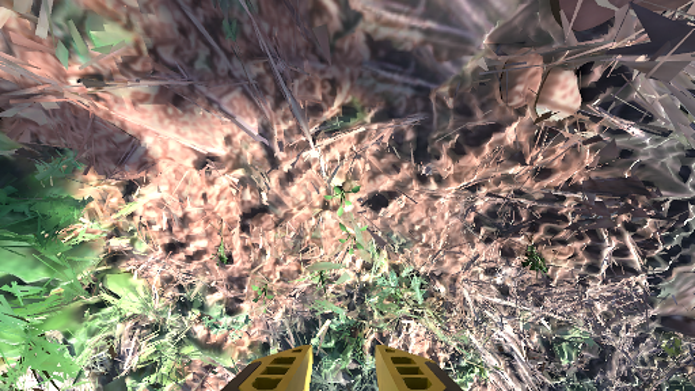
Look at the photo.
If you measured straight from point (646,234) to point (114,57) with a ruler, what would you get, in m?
0.528 meters
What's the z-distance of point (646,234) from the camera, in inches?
9.7 inches
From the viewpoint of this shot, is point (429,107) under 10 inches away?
Yes
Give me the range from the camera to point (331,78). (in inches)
7.7 inches
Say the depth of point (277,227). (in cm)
27.7 centimeters
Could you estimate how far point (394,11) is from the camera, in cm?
17.0 centimeters
